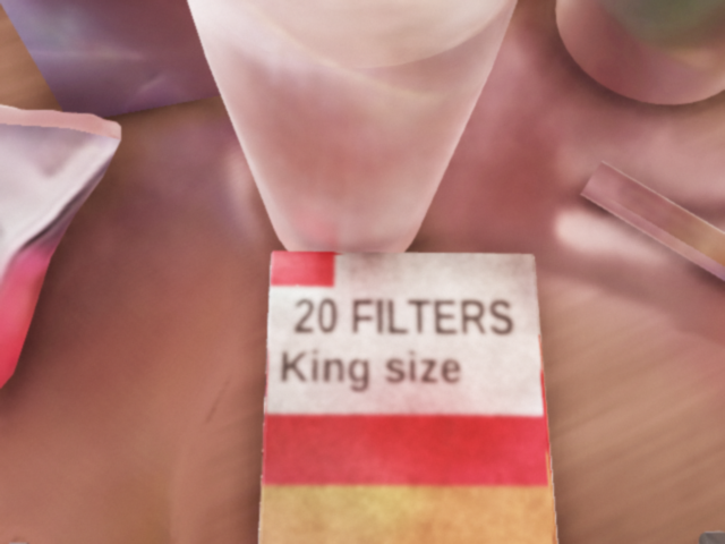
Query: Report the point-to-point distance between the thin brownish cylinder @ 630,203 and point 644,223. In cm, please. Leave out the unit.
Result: 0.6
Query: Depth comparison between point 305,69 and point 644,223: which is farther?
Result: point 644,223
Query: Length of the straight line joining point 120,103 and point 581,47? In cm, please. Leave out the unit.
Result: 12.2
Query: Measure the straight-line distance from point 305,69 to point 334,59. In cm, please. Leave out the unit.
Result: 0.6
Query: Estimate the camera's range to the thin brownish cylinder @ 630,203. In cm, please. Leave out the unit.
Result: 20.2
